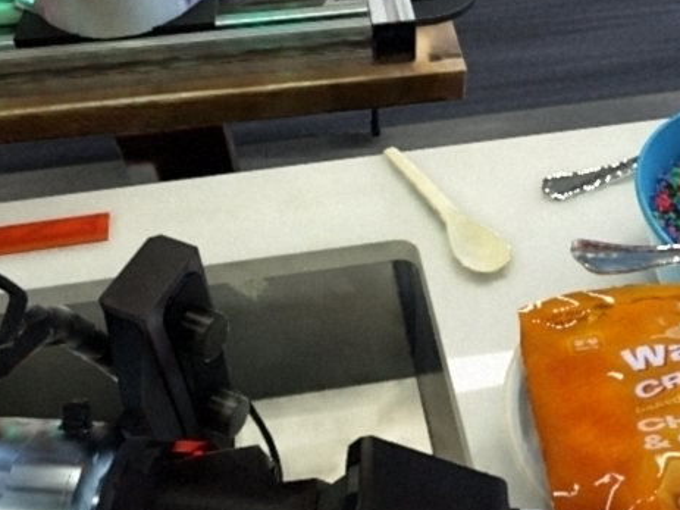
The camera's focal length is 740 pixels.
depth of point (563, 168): 526 mm
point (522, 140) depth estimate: 550 mm
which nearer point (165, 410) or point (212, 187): Point (165, 410)
